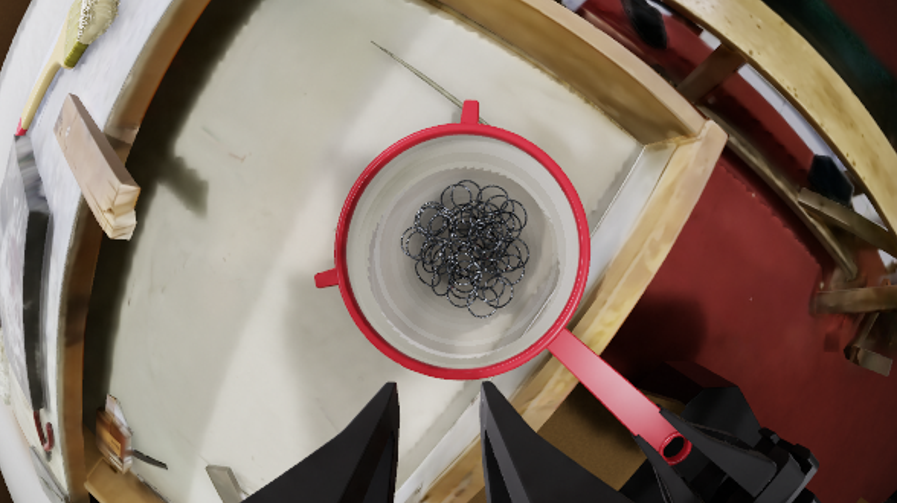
Operator: Sideways and up-down adjustment to point the claw at the dark slab at (37, 203) in centimetres? Digits only. Count left and down as positive.
Robot: [29.0, -6.4]
Operator: to reach the red sieve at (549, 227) do the jaws go right? Reply YES or NO.
Robot: YES
Operator: how far till the fingertips are even with the dark slab at (37, 203)
Give it in centimetres. Digits only.
Robot: 6.6
Operator: To point the jaws dead-on at the wooden block at (115, 218), how much should they move horizontally and vertically in the gripper's frame in centimetres? Digits only. Use signs: + is left and down.
Robot: [15.2, -5.1]
